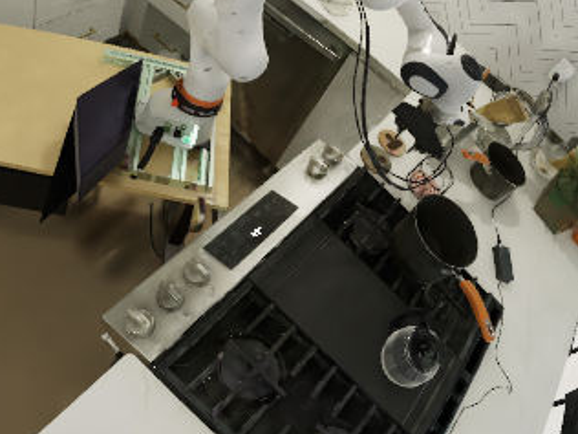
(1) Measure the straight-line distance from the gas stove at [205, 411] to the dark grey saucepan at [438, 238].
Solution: 72.1 centimetres
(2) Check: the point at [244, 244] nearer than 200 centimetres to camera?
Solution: Yes
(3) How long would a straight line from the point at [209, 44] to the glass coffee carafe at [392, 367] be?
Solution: 79.2 centimetres
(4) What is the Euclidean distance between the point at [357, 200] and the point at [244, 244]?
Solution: 37.6 centimetres
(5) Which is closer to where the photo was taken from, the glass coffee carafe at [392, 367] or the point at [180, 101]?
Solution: The glass coffee carafe at [392, 367]
